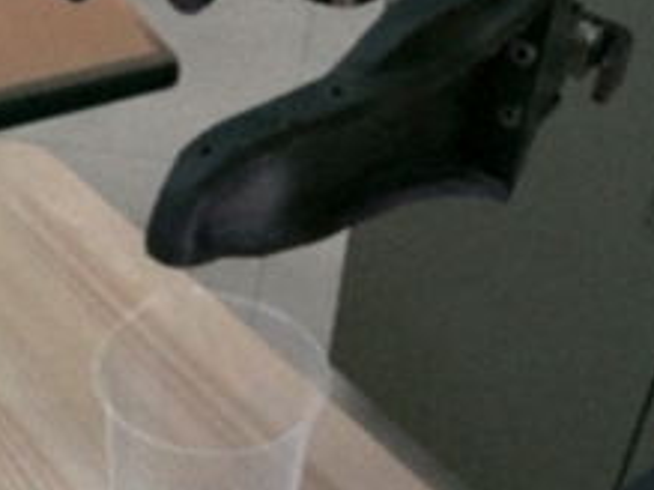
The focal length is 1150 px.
Which of the clear beaker at pixel 189,464 and the spot at pixel 539,198 is at the greater distance from the camera?
[A] the clear beaker at pixel 189,464
[B] the spot at pixel 539,198

[B] the spot at pixel 539,198

Q: distance between the clear beaker at pixel 189,464 and the spot at pixel 341,464?
[A] 13.5 cm
[B] 6.9 cm

[A] 13.5 cm

Find the depth of the spot at pixel 550,345.
[A] 57.8 cm
[B] 125.5 cm

[B] 125.5 cm

What's the range from the camera to the spot at pixel 389,177?
[A] 41.0 cm
[B] 79.5 cm
[C] 10.9 cm
[D] 21.1 cm

[D] 21.1 cm

Check whether the distance from the camera to the spot at pixel 341,464 exceeds 70 cm.
[A] Yes
[B] No

[B] No

